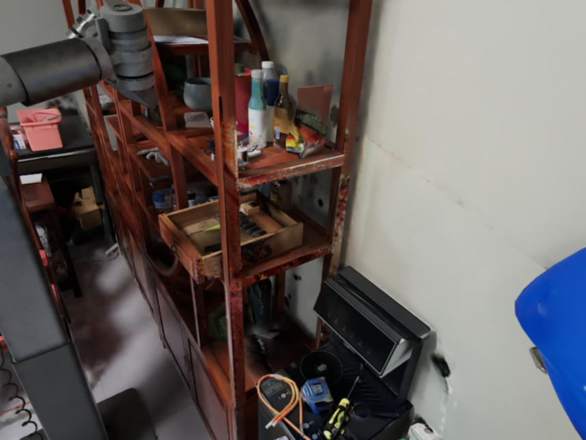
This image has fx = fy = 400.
Q: Which is farther from the spot the photo was taken from, the translucent bag near (200,122) or the wooden drawer near (192,260)?
A: translucent bag
Q: Depth check: which is nearer the camera, the surface at (303,262) or the cabinet door near (173,331)?
A: surface at (303,262)
Q: Which of the surface at (167,27) and the surface at (149,271) is at the front, depth-wise?
A: surface at (167,27)
